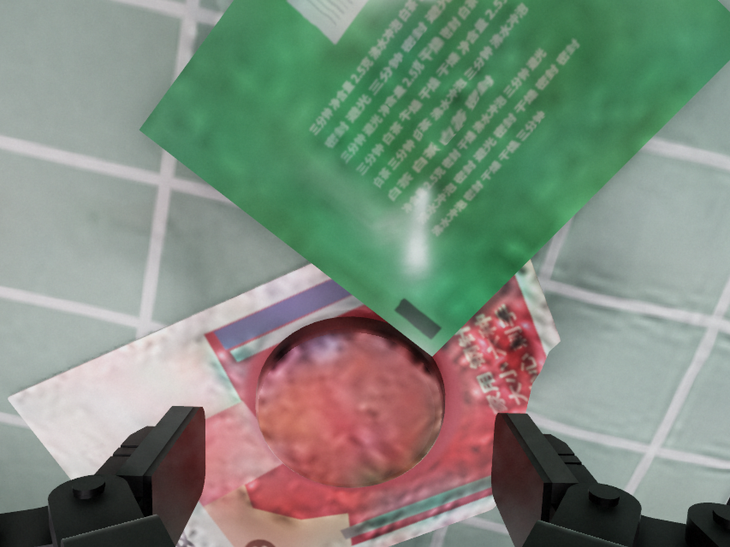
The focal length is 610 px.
Operator: Can you estimate how far the surface at (80, 517) is from the surface at (251, 343)? No need to be exact.
Robot: Roughly 3 in.
Operator: Could you estimate how far the surface at (80, 517) is from the camera? No need to be exact.
Robot: Somewhere near 4 in.
Operator: For this image, determine the depth of the surface at (359, 336). No need to be exact.
Robot: The camera is 6 in from the surface at (359, 336).
Operator: Depth of the surface at (365, 355) from the viewer? No need to be exact.
Robot: The depth is 6 in.
Operator: What distance is the surface at (294, 102) from the camera at? No need to be exact.
Robot: It's about 5 in away.
Operator: If I'm looking through this camera, how far away is the surface at (244, 303)? No need to be exact.
Robot: 6 in.
